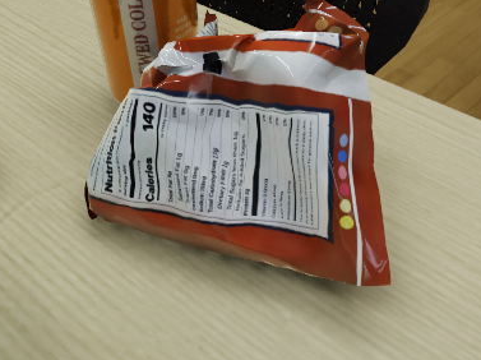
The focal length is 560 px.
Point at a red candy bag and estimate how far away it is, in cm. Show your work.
Pixel: (294, 138)
Edges: (232, 256), (287, 29)
Size in pixels = √((287 − 232)² + (256 − 29)²) = 234 px
Actual size ≈ 9.8 cm
Distance = focal length × actual size ÷ size in pixels = 560 × 9.8 ÷ 234 = 23.5 cm
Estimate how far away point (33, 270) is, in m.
0.254
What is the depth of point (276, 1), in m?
0.693
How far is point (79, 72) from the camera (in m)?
0.365
